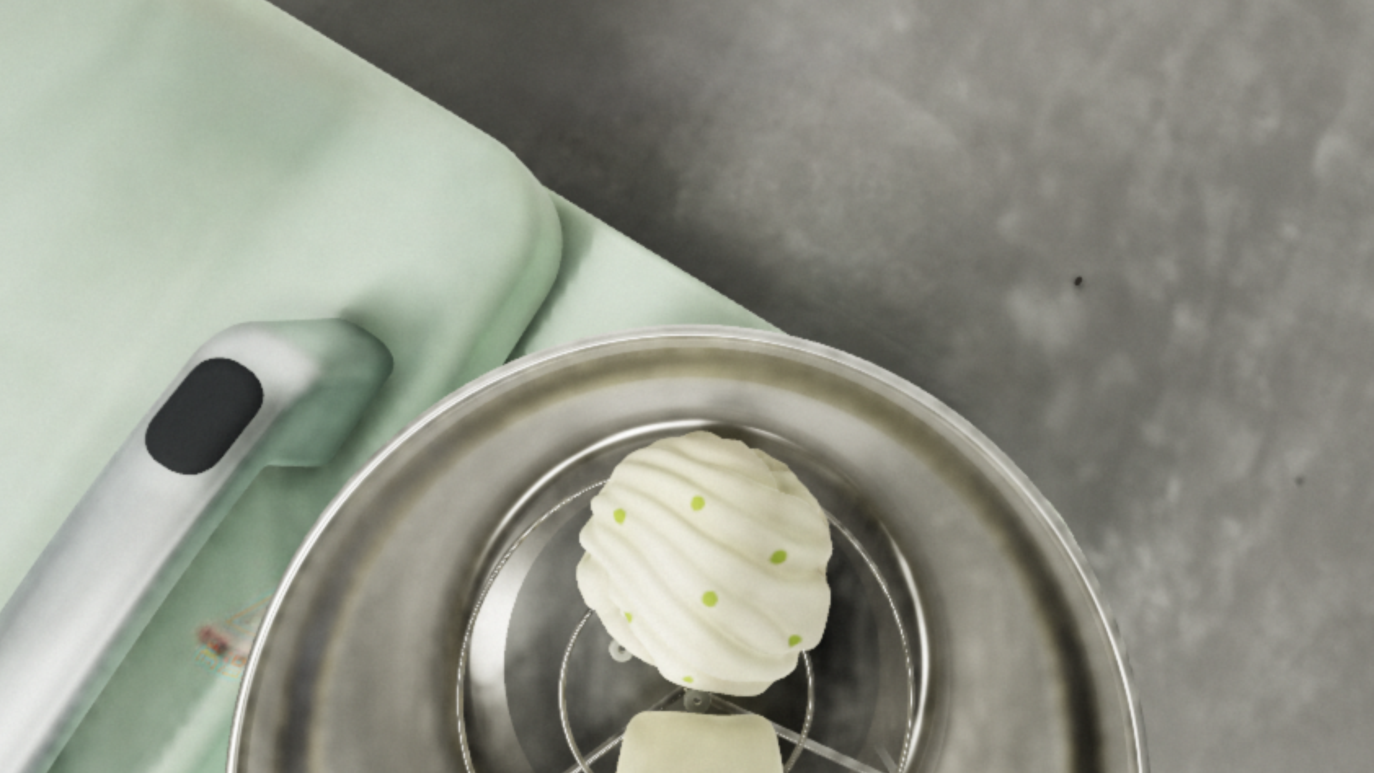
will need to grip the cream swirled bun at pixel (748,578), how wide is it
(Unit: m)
0.054 m
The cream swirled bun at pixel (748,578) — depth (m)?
0.157 m
